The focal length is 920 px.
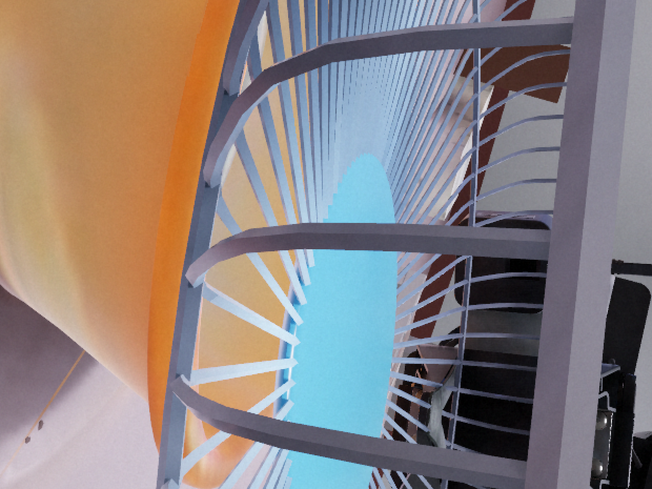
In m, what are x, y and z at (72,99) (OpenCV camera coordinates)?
(-0.095, -0.054, 0.350)

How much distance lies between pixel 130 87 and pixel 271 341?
308 mm

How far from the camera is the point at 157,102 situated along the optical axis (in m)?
0.328

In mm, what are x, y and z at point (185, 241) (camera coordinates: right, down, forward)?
(-47, -1, 310)

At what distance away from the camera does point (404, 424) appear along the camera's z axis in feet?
1.325

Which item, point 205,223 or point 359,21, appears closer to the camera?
point 205,223

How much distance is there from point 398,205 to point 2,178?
198mm

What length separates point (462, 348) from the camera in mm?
354

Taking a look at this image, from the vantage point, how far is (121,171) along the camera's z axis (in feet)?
1.122

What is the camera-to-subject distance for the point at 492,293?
40.3 cm

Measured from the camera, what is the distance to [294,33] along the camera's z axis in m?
0.136

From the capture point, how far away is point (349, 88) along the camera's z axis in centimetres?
19.2

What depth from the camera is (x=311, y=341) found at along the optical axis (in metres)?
0.187

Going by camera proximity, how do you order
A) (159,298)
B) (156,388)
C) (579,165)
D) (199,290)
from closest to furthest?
(579,165)
(199,290)
(159,298)
(156,388)

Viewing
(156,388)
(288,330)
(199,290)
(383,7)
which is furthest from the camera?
(156,388)

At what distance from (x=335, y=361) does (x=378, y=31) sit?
74 millimetres

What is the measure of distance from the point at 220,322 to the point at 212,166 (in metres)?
0.522

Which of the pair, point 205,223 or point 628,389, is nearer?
point 205,223

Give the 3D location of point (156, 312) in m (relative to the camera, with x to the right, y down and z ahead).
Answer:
(-0.060, 0.024, 0.325)

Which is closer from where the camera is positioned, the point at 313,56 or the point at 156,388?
the point at 313,56

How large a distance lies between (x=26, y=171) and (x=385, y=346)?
0.606ft

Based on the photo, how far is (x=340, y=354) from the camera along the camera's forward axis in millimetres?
212

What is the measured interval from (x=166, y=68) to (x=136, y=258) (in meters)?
0.073
